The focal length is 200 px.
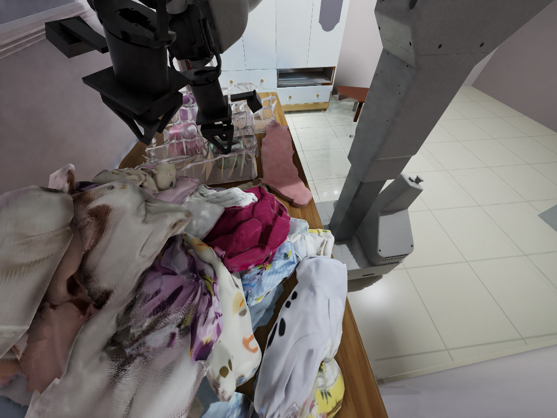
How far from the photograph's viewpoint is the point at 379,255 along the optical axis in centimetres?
103.4

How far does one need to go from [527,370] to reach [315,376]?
103.0 centimetres

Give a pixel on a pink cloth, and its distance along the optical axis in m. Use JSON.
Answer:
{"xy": [279, 168], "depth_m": 0.556}

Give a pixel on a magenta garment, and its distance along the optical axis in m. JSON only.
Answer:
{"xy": [229, 238], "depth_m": 0.287}

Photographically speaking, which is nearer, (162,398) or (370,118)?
(162,398)

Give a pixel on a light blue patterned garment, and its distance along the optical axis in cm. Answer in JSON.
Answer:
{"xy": [274, 265], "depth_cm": 31.4}

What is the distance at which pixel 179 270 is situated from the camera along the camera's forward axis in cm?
21.4

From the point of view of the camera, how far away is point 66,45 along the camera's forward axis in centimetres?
23.1

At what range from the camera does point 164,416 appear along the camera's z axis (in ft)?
0.565

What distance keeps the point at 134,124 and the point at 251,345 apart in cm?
35.5

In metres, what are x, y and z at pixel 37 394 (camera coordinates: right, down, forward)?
(-0.187, 0.144, 0.154)

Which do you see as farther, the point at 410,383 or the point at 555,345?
the point at 555,345

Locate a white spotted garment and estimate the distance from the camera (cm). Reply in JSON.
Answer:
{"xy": [307, 333], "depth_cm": 27.0}

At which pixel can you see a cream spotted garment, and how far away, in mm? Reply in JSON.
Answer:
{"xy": [229, 364], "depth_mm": 217}

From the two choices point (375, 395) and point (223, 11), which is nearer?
point (375, 395)

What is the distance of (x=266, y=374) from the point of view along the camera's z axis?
0.263 meters

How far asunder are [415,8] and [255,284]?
60.3 cm

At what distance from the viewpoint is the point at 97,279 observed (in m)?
0.188

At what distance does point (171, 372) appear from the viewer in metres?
0.181

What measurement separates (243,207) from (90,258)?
0.203m

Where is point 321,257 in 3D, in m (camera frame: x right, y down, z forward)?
(0.073, 0.082, 0.336)

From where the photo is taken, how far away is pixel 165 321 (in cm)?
18.7

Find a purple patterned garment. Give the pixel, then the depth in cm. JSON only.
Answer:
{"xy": [179, 293], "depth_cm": 19.5}
